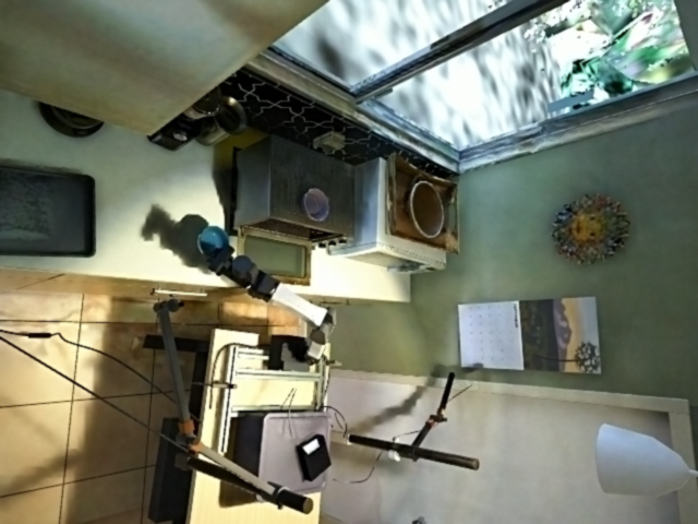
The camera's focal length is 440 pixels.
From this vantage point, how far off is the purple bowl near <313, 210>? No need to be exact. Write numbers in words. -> one hundred fifty-nine centimetres
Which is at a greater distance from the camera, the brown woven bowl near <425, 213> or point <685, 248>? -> the brown woven bowl near <425, 213>
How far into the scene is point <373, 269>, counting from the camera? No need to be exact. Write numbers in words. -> two hundred twenty-one centimetres
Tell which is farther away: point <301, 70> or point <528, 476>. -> point <528, 476>
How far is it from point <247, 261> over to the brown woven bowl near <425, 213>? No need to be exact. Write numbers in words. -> ninety-nine centimetres
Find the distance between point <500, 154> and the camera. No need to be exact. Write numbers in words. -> two hundred thirteen centimetres
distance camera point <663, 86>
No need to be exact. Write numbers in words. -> one hundred sixty-eight centimetres
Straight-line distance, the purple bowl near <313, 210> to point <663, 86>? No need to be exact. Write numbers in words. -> one hundred forty-two centimetres
